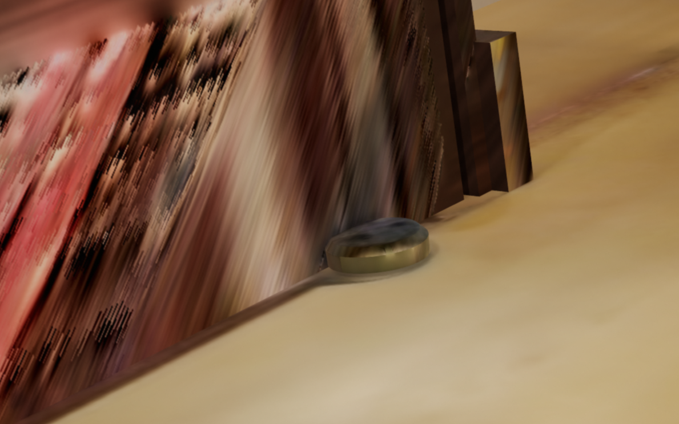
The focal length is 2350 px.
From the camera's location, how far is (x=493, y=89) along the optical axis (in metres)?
2.213

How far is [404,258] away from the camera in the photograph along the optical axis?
205.7 cm

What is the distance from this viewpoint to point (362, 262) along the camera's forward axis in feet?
6.740

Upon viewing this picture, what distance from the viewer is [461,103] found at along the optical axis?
221.8 centimetres

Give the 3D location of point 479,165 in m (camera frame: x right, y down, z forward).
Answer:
(0.133, -0.044, 2.237)

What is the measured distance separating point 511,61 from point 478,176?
0.114m

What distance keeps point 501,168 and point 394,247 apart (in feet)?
0.731

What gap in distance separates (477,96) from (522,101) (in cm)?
4.8

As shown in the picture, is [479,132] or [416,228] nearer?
[416,228]

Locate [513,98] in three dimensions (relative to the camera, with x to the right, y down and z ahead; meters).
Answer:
(0.165, -0.108, 2.233)

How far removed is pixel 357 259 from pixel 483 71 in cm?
26.5

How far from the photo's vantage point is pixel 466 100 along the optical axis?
87.13 inches

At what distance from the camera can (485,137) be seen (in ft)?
7.345

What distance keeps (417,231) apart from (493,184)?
19.6 cm

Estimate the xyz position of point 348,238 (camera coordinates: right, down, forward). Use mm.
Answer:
(8, 24, 2086)

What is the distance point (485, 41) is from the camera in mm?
2206

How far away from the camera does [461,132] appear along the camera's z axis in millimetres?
2229

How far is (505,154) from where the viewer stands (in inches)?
87.84

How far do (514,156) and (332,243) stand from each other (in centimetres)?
24.9
